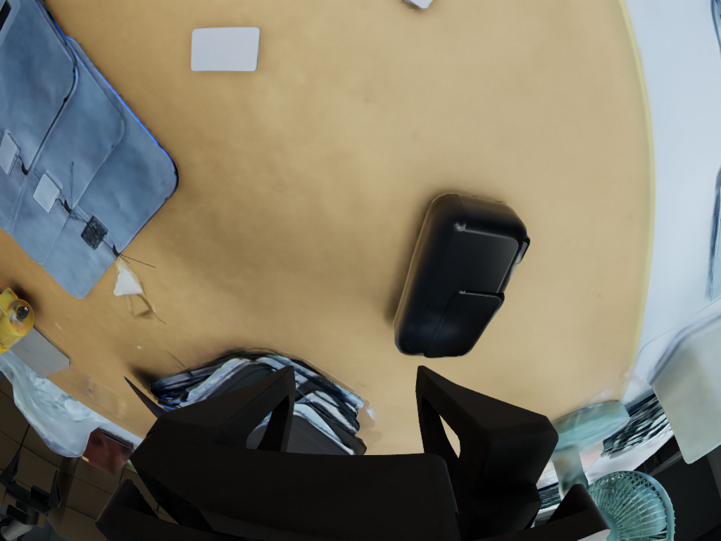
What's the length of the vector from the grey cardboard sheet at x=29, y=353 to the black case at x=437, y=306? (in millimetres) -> ~561 mm
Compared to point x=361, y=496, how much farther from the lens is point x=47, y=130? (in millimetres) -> ~69 mm
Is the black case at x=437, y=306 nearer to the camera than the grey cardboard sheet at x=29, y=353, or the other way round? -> The black case
